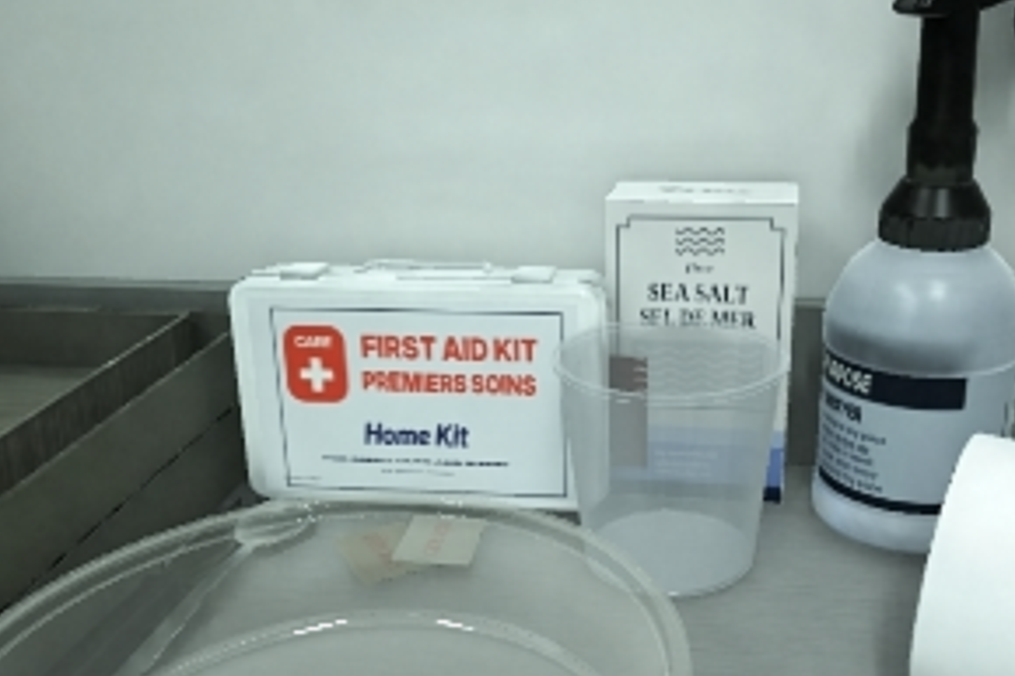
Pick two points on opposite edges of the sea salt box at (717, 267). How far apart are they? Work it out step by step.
Physical size ≈ 9.8 cm
Edges: (605, 267), (793, 267)
Apparent size = 793 - 605 = 188 px
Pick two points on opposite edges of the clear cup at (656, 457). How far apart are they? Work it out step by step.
Physical size ≈ 9.5 cm
Edges: (570, 457), (770, 457)
Apparent size = 770 - 570 = 200 px
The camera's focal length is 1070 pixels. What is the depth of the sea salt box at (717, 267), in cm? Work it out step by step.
Distance = focal length · physical size / apparent size = 1070 · 9.8 / 188 = 55.8 cm
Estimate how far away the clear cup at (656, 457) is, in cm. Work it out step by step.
Distance = focal length · physical size / apparent size = 1070 · 9.5 / 200 = 50.8 cm
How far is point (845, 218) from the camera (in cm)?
61.0
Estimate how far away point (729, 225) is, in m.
0.55
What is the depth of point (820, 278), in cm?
62.5
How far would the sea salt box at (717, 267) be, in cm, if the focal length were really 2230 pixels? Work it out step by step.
Distance = focal length · physical size / apparent size = 2230 · 9.8 / 188 = 116.2 cm
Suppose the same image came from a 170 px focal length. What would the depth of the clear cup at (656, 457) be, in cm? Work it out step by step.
Distance = focal length · physical size / apparent size = 170 · 9.5 / 200 = 8.1 cm
